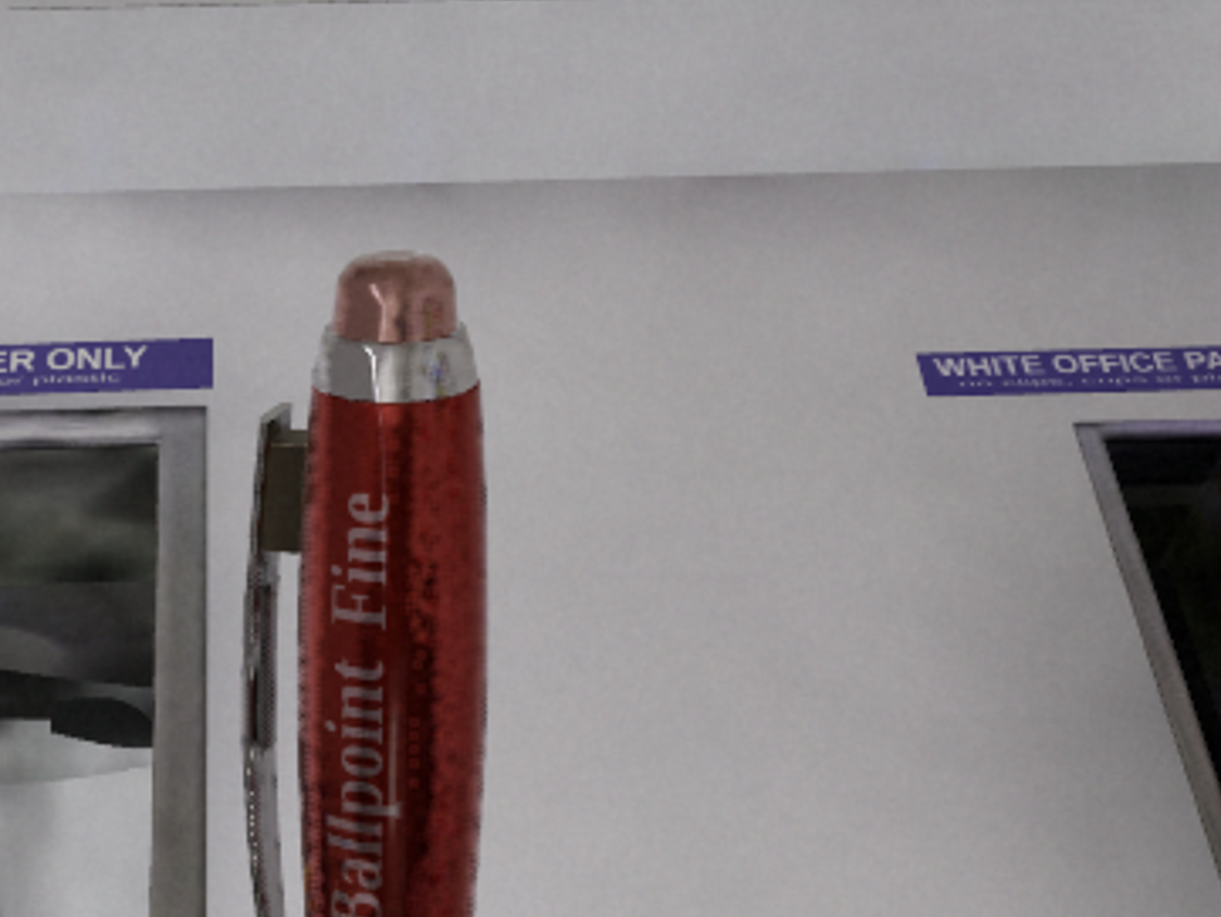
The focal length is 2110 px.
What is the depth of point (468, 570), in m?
0.137
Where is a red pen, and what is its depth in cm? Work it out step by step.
Pixel: (380, 895)
Opposite edges: (244, 774), (482, 774)
Span in pixels = 482 - 244 = 238 px
True span ~ 1.7 cm
Depth = focal length * true span / span in pixels = 2110 * 1.7 / 238 = 15.1 cm
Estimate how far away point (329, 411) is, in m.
0.135
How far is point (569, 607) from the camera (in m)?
0.747
